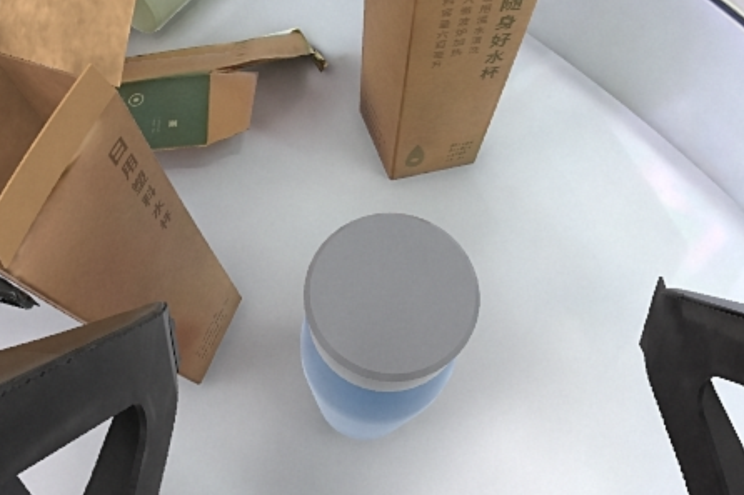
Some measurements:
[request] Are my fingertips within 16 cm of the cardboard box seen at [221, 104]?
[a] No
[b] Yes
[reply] [a] No
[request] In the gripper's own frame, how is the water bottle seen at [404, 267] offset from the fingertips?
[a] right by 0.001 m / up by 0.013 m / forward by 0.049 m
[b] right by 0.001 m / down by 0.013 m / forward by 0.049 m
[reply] [b] right by 0.001 m / down by 0.013 m / forward by 0.049 m
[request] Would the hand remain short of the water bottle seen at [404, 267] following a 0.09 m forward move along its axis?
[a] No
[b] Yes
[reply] [a] No
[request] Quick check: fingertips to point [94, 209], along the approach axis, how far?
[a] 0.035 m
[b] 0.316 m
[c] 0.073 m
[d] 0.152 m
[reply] [c] 0.073 m
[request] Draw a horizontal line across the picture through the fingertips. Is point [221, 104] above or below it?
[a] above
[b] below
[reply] [a] above
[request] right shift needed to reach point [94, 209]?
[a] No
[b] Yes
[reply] [a] No
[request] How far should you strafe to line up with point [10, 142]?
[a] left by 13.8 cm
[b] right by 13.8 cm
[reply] [a] left by 13.8 cm
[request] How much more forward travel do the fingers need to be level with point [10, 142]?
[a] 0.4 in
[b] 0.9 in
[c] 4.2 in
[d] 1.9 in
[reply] [c] 4.2 in
